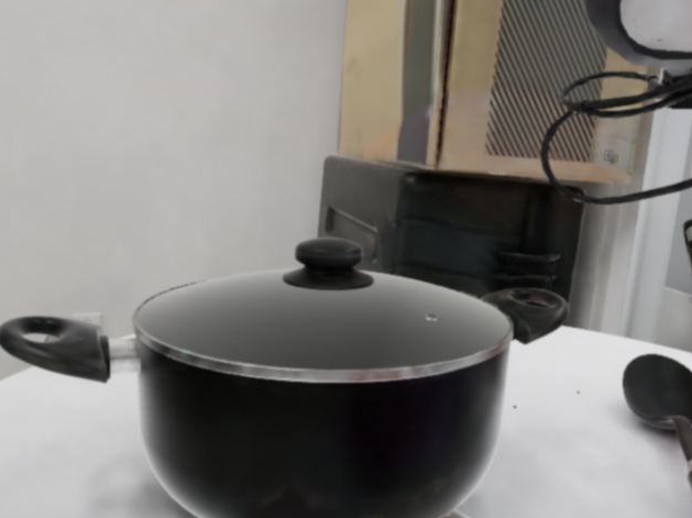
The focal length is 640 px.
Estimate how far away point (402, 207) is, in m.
1.030
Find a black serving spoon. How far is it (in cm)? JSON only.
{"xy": [655, 404], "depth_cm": 62.1}
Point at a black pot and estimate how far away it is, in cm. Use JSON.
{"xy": [338, 496], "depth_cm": 32.6}
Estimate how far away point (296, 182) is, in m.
1.645
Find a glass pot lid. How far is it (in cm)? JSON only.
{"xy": [210, 326], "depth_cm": 35.4}
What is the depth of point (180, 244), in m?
1.596
